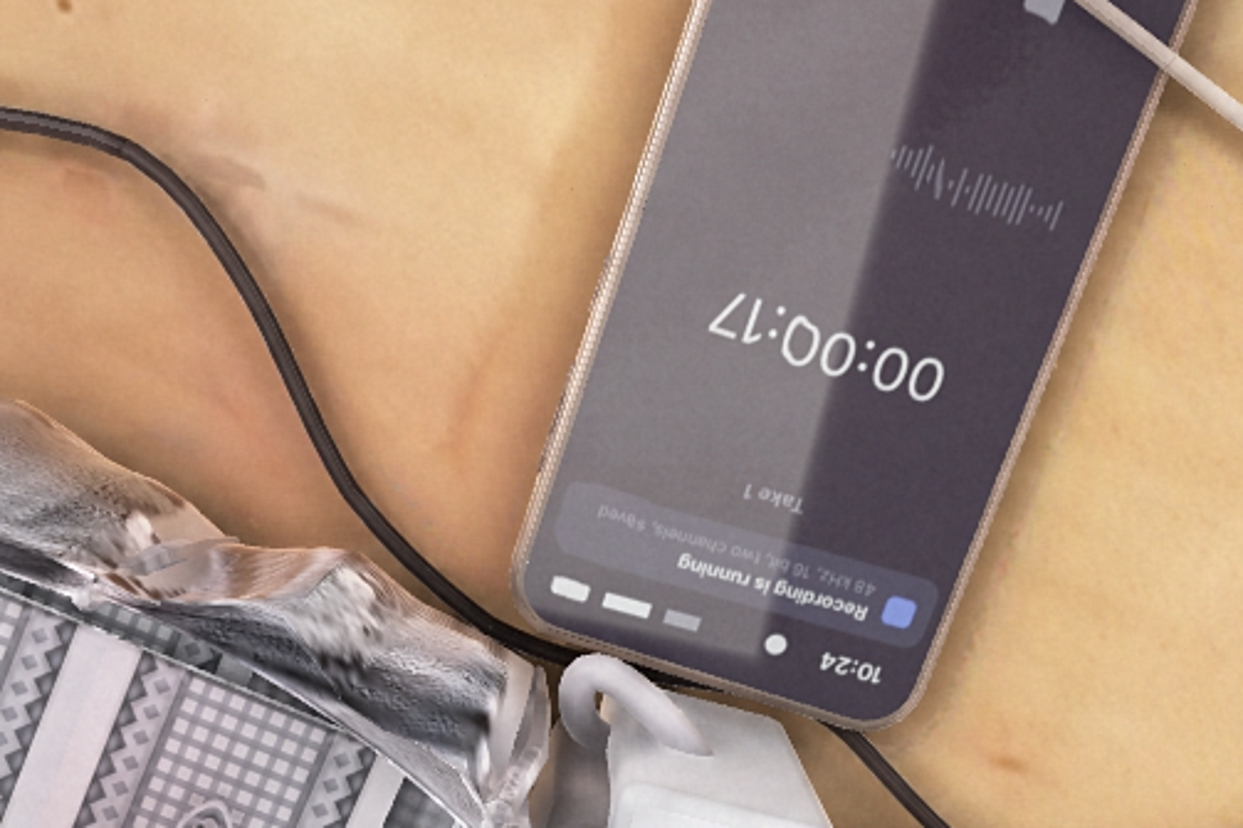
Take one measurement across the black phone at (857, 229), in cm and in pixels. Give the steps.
Actual size ~ 7.8 cm
Endpoints: (642, 158), (1076, 302)
Size in pixels = sqrt((1076 - 642)**2 + (302 - 158)**2) = 457 px
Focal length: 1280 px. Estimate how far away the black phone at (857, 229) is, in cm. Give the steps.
Distance from the camera = focal length * actual size / size in pixels = 1280 * 7.8 / 457 = 21.8 cm
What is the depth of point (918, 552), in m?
0.226
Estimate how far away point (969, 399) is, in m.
0.221
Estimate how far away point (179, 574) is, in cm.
19.6
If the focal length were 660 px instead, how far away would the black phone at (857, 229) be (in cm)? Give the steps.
Distance from the camera = focal length * actual size / size in pixels = 660 * 7.8 / 457 = 11.3 cm
